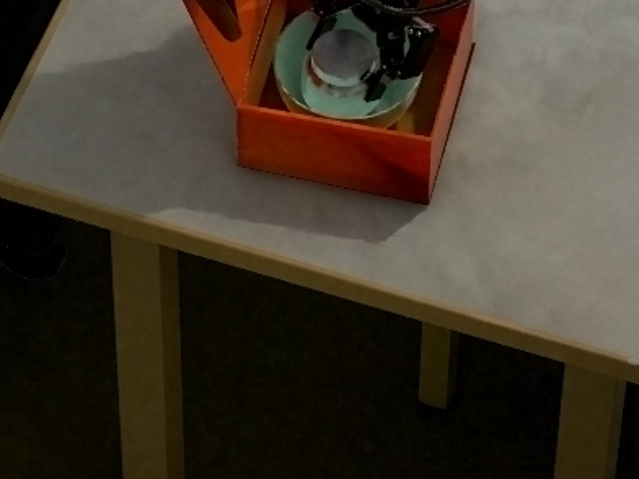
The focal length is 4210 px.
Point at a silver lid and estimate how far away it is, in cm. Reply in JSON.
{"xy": [341, 51], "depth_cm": 419.6}
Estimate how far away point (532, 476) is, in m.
4.879
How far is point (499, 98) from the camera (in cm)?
426.8
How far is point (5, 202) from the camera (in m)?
4.997
